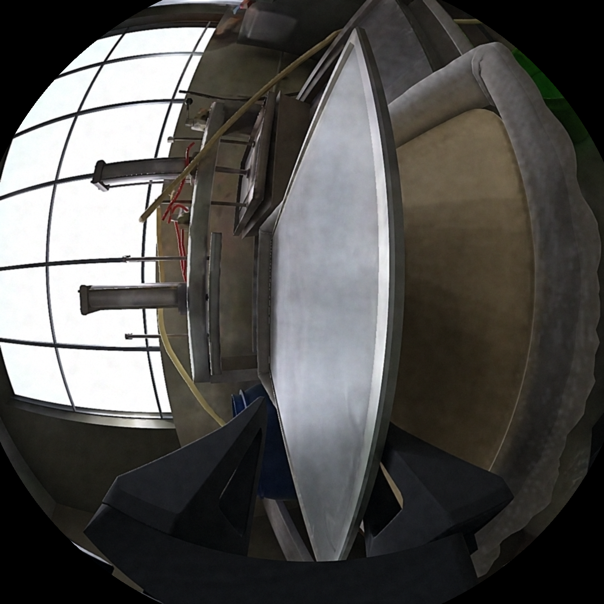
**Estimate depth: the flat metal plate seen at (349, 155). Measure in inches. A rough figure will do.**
approx. 3 in

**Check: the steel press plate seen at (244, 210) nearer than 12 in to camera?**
no

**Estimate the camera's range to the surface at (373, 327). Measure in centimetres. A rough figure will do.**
approx. 6 cm

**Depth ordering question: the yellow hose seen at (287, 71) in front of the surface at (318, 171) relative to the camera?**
no

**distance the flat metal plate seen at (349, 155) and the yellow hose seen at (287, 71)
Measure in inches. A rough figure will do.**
approx. 26 in

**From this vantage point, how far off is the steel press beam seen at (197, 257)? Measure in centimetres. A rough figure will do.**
approx. 60 cm

